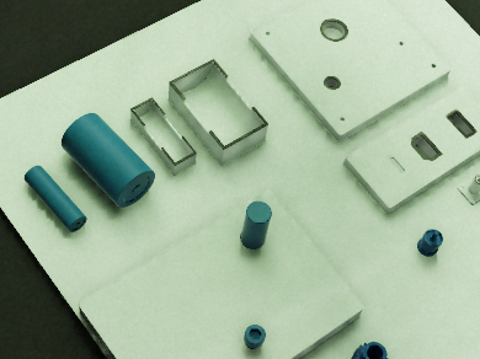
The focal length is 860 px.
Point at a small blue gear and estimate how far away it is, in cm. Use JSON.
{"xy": [364, 351], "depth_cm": 53.9}
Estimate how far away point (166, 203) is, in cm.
58.6
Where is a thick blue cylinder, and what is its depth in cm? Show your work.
Pixel: (81, 145)
Edge pixels: (72, 123), (142, 196)
Size in pixels = sqrt((142 - 72)**2 + (196 - 123)**2) = 101 px
Physical size ~ 6.6 cm
Distance = focal length * physical size / size in pixels = 860 * 6.6 / 101 = 56.2 cm
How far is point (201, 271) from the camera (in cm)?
55.4
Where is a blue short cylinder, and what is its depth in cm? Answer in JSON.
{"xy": [257, 224], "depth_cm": 53.4}
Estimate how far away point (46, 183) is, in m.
0.564
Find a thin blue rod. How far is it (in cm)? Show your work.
Pixel: (42, 189)
Edge pixels: (29, 169), (81, 227)
Size in pixels = sqrt((81 - 29)**2 + (227 - 169)**2) = 78 px
Physical size ~ 5.2 cm
Distance = focal length * physical size / size in pixels = 860 * 5.2 / 78 = 57.3 cm
